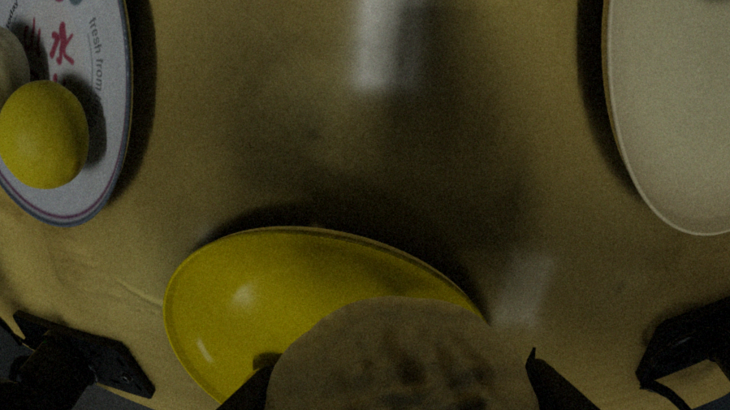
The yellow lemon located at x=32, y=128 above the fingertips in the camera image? yes
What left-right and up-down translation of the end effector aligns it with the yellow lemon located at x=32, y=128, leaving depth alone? 16.8 cm left, 6.1 cm up
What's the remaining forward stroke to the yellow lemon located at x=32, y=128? 4.7 cm
